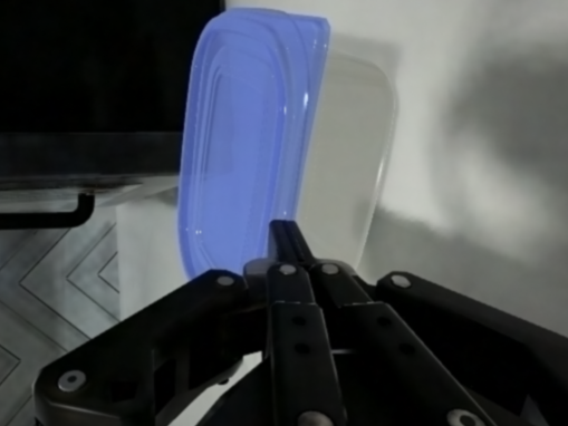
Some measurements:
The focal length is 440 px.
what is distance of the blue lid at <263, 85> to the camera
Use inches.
Somewhere near 7.1in.

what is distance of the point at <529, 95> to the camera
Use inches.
Somewhere near 6.5in.

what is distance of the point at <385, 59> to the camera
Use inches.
Somewhere near 8.7in.

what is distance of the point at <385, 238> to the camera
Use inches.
Somewhere near 9.0in.

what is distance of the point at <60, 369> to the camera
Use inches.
Somewhere near 3.2in.

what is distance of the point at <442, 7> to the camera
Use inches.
Somewhere near 7.5in.

